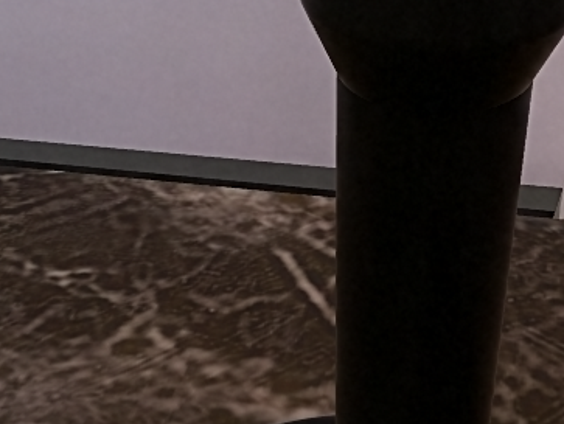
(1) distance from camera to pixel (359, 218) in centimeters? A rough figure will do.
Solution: 8 cm or so.
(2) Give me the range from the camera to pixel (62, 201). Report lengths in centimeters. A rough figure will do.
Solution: It's 27 cm away.
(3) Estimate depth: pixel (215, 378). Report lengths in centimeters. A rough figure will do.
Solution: The depth is 21 cm.
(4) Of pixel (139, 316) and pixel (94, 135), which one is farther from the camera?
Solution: It's pixel (94, 135).
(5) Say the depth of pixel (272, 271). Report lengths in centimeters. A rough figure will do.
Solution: It's roughly 24 cm from the lens.
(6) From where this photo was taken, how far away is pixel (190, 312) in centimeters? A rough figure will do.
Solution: Pixel (190, 312) sits about 23 cm away.
